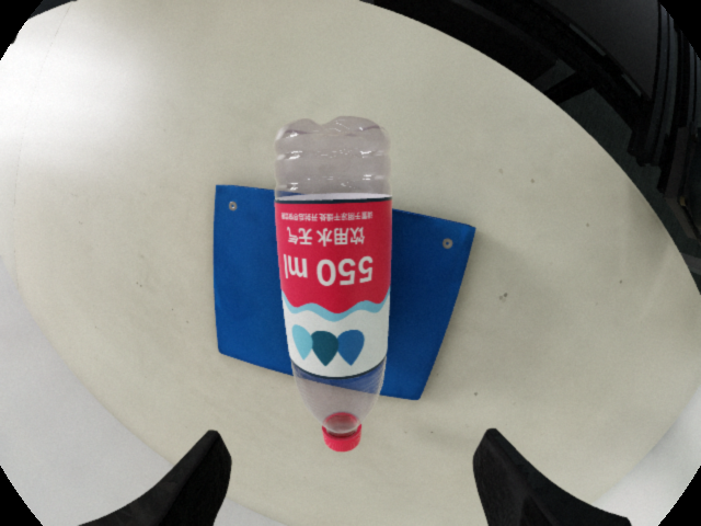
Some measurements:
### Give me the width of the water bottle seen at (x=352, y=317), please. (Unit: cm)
About 5.7 cm, judging by the image.

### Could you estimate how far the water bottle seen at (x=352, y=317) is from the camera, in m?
Somewhere near 0.134 m.

